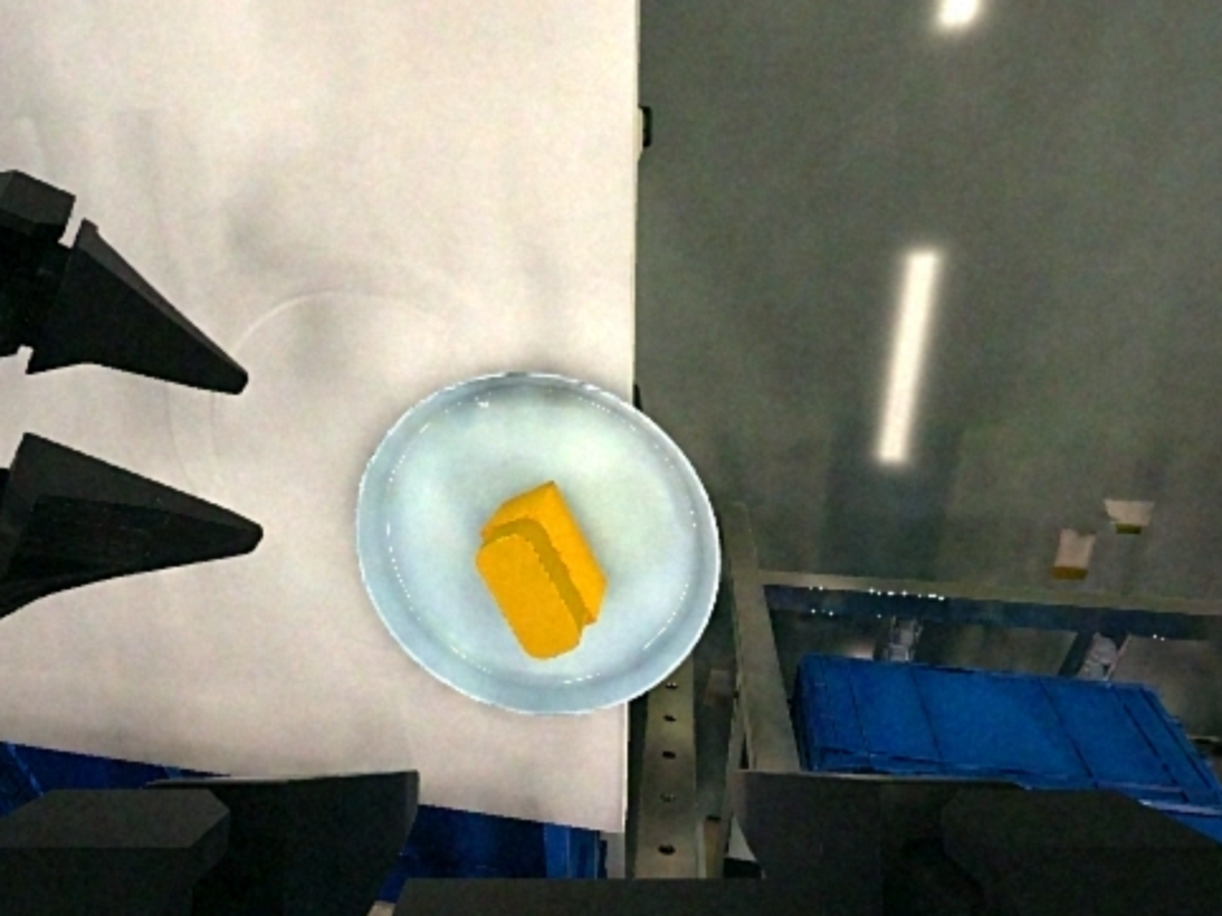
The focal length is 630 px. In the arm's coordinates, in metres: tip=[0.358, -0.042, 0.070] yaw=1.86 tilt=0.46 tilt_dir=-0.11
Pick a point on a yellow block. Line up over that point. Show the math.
Yellow block: at (547, 542)
Going straight down, the gripper lands at: (625, 541)
Gap right in the picture: about -0.030 m
Gap up in the picture: about 0.017 m
Picture right, in the arm's axes = (cos(yaw), sin(yaw)) = (cos(1.86), sin(1.86)) = (-0.285, 0.958)
Picture up, in the arm's axes = (-sin(yaw), cos(yaw)) = (-0.958, -0.285)
Move = gap right * picture right + gap up * picture up = -0.030 * (-0.285, 0.958) + 0.017 * (-0.958, -0.285) = (-0.008, -0.034) m
New position = tip + move = (0.358, -0.042) + (-0.008, -0.034) = (0.350, -0.076) m
Distance to move = sqrt((-0.008)^2 + (-0.034)^2) = 0.035 m
Lined up already (within 0.02 m)? 0.035 >= 0.02, so no
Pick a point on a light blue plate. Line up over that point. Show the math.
Light blue plate: at (616, 476)
Going straight down, the gripper lands at: (625, 541)
Gap right in the picture: about -0.006 m
Gap up in the picture: about 0.034 m
Picture right, in the arm's axes = (cos(yaw), sin(yaw)) = (cos(1.86), sin(1.86)) = (-0.285, 0.958)
Picture up, in the arm's axes = (-sin(yaw), cos(yaw)) = (-0.958, -0.285)
Move = gap right * picture right + gap up * picture up = -0.006 * (-0.285, 0.958) + 0.034 * (-0.958, -0.285) = (-0.031, -0.015) m
New position = tip + move = (0.358, -0.042) + (-0.031, -0.015) = (0.327, -0.057) m
Distance to move = sqrt((-0.031)^2 + (-0.015)^2) = 0.034 m
Lined up already (within 0.02 m)? 0.034 >= 0.02, so no
